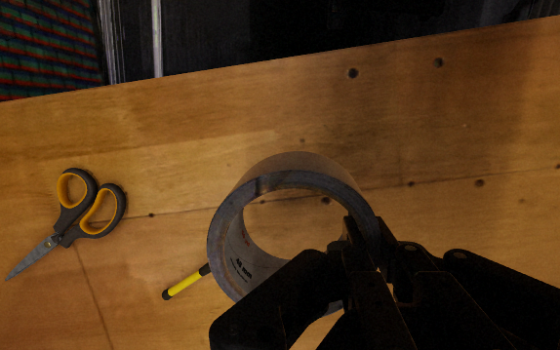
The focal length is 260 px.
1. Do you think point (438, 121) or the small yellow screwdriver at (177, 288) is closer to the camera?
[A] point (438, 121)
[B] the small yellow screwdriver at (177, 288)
A
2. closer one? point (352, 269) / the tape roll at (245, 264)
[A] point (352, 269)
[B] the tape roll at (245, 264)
A
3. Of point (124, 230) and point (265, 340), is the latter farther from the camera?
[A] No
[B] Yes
A
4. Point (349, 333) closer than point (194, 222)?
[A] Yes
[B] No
A
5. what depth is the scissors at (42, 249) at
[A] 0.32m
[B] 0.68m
A
